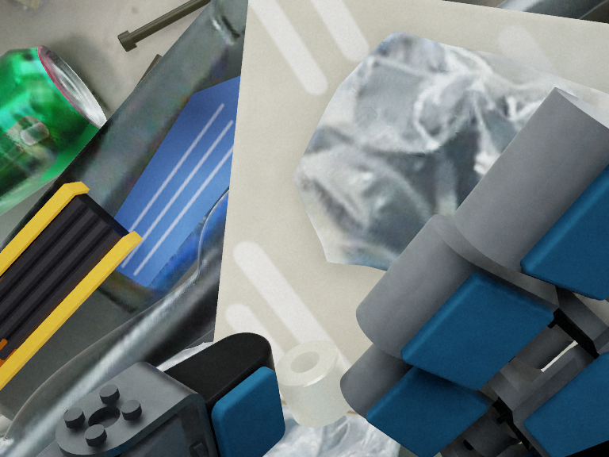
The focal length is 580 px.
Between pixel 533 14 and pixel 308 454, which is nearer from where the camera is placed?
pixel 533 14

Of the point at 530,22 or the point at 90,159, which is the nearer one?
the point at 530,22

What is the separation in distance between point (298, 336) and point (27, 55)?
19.8cm

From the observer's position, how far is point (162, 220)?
10.86 inches

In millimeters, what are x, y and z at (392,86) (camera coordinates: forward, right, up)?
(168, 25, 41)

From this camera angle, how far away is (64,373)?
253mm

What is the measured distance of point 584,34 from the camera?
179 mm

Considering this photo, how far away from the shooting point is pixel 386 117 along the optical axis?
0.16 meters

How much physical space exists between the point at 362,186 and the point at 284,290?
0.142 ft

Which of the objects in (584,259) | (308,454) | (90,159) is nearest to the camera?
(584,259)

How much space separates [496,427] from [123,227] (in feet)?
0.64

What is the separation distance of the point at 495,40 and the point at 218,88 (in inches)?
5.27

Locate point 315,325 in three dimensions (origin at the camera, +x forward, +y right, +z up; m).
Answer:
(0.187, 0.003, -0.031)

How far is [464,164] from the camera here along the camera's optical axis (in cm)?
15.9

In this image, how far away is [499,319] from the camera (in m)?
0.10

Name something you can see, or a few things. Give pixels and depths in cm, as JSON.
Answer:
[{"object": "off-white spacer", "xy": [308, 375], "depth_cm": 14.3}, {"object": "dark grey bolt", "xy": [128, 40], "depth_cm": 31.8}]

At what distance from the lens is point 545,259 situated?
3.36 inches

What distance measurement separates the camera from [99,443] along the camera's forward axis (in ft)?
0.36
